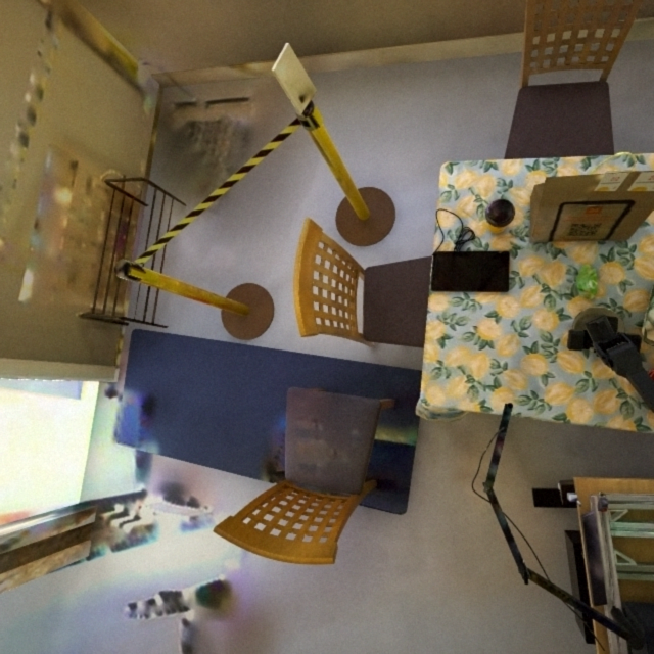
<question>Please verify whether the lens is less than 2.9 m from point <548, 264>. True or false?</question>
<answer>true</answer>
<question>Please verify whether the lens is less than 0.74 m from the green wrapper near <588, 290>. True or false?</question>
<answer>false</answer>
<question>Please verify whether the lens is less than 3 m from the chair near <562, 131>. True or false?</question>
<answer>true</answer>
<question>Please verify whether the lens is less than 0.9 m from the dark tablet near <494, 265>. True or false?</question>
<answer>false</answer>
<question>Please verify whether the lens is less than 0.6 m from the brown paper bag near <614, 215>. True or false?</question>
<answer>false</answer>
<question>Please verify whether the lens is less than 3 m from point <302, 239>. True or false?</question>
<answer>true</answer>
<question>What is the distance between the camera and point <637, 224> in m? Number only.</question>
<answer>1.37</answer>
